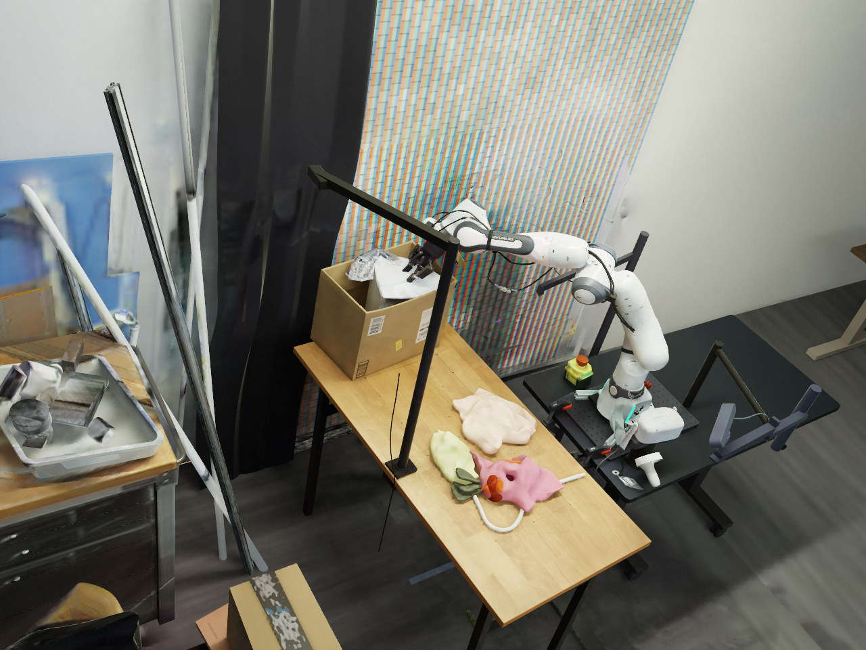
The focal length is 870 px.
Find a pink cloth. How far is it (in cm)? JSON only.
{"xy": [517, 486], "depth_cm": 267.2}
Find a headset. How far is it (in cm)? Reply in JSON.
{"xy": [670, 427], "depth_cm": 287.0}
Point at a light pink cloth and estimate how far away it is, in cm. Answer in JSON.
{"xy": [499, 418], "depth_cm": 287.9}
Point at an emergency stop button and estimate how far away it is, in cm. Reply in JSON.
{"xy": [581, 368], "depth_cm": 322.7}
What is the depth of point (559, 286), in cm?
414.9
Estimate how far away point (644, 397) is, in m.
3.079
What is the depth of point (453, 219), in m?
2.861
